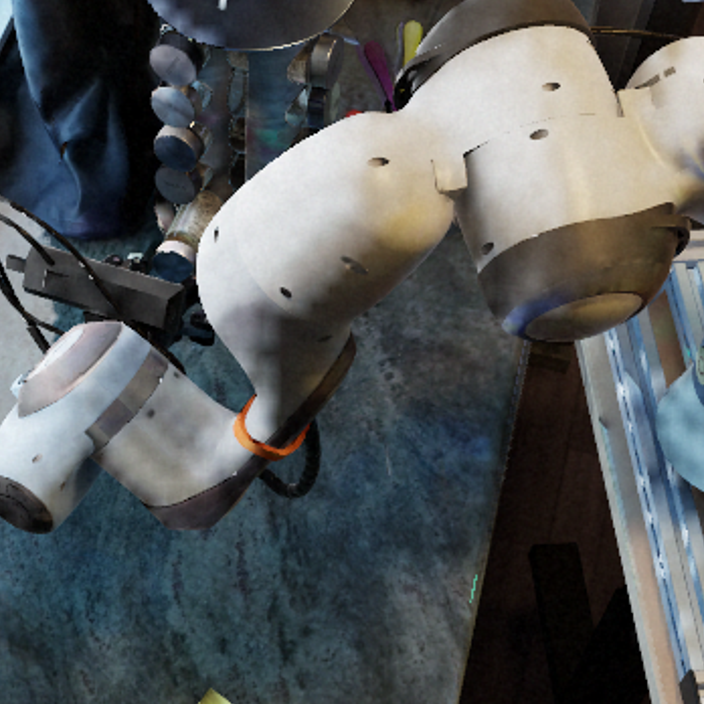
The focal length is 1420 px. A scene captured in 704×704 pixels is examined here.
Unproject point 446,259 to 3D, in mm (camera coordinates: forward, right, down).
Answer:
(1480, 96, -95)

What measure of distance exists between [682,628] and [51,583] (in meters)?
0.552

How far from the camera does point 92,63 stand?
1440 millimetres

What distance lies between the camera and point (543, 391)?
8.125ft

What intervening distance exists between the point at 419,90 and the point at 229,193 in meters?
0.580

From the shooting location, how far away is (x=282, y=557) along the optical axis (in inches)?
50.64

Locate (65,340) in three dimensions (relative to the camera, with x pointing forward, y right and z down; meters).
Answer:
(1.101, -0.224, -0.009)

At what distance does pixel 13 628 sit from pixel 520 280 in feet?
2.115

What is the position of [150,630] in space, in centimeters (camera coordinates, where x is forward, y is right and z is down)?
(123.9, -17.6, 24.4)

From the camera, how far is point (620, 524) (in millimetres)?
1344

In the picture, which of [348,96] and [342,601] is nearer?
[342,601]

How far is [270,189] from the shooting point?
2.765ft

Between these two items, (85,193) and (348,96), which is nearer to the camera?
(85,193)

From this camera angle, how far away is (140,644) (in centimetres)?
123.1

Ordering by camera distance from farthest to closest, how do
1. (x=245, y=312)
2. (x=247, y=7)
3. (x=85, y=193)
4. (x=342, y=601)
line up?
(x=85, y=193), (x=342, y=601), (x=247, y=7), (x=245, y=312)

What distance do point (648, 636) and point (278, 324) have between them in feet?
1.883

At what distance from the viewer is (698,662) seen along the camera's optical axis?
1231 mm

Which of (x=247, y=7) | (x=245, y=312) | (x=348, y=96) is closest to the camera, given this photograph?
(x=245, y=312)

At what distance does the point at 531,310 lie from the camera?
0.807 m

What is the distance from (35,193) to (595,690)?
0.957 meters

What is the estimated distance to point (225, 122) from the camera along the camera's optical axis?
1311mm

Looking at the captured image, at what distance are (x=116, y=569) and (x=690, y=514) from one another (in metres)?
0.519
